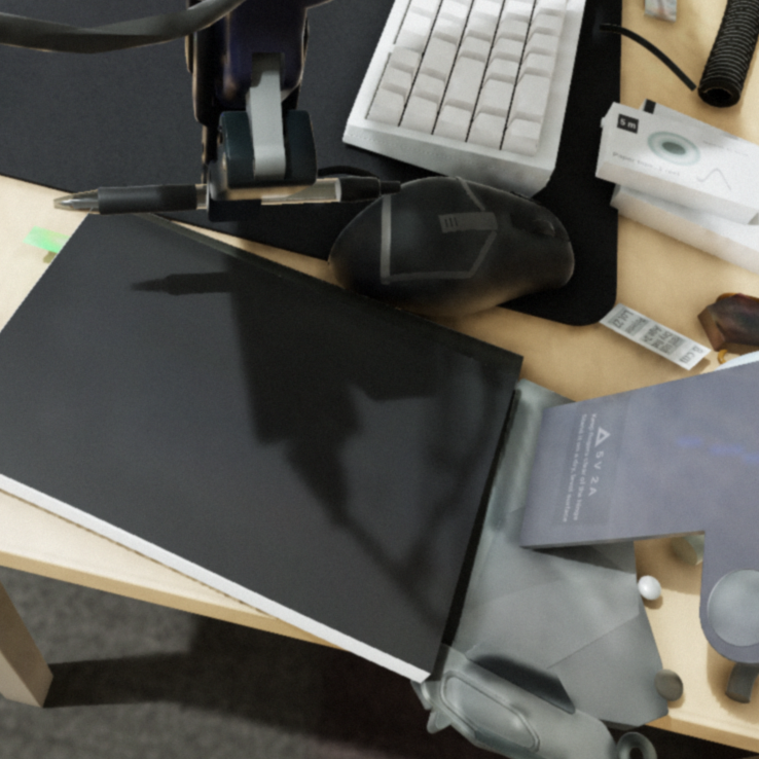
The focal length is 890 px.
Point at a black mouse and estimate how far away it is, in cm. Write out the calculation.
Position in the image: (407, 257)
Edges: (333, 246), (571, 246)
Apparent size = 571 - 333 = 238 px
Actual size ≈ 12.8 cm
Distance from the camera = focal length × actual size / apparent size = 890 × 12.8 / 238 = 47.9 cm
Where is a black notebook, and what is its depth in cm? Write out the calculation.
Position in the image: (295, 438)
Edges: (7, 320), (470, 531)
Apparent size = √((470 - 7)² + (531 - 320)²) = 509 px
Actual size ≈ 21.7 cm
Distance from the camera = focal length × actual size / apparent size = 890 × 21.7 / 509 = 37.9 cm
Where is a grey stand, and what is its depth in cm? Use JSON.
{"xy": [548, 583], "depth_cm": 37.9}
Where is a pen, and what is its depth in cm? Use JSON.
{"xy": [117, 197], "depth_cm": 35.2}
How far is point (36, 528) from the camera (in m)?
0.371
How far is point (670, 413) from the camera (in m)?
0.365
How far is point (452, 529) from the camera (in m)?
0.369
